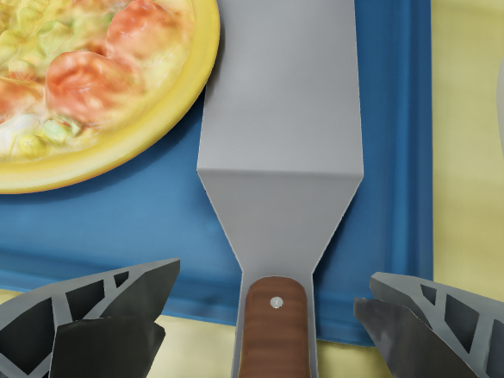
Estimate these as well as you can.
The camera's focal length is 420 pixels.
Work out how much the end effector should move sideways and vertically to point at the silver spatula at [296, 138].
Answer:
right: 10 mm, up: 32 mm
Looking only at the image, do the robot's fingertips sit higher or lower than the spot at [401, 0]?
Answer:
lower
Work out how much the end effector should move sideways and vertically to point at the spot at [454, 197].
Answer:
right: 82 mm, up: 7 mm
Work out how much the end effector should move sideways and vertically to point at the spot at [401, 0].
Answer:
right: 69 mm, up: 101 mm
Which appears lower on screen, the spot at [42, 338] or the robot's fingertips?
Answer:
the spot at [42, 338]
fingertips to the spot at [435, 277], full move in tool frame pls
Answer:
right: 68 mm, down: 22 mm, forward: 52 mm
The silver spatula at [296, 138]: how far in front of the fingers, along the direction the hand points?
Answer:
86 mm
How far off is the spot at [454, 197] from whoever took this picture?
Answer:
190 mm
